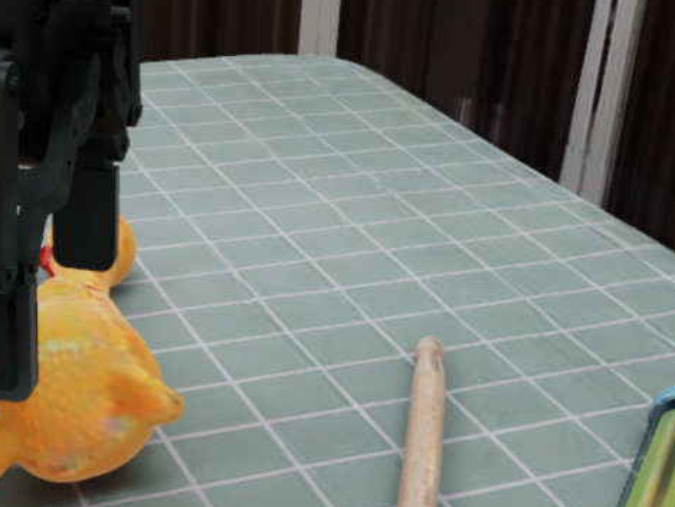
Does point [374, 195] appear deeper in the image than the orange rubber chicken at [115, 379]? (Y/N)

Y

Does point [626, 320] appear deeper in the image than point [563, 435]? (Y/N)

Y

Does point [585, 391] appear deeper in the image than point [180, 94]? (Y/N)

N

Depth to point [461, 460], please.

591 millimetres

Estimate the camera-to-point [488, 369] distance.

668 millimetres

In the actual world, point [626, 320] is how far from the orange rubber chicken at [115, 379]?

319 millimetres

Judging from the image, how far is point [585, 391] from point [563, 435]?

47 millimetres

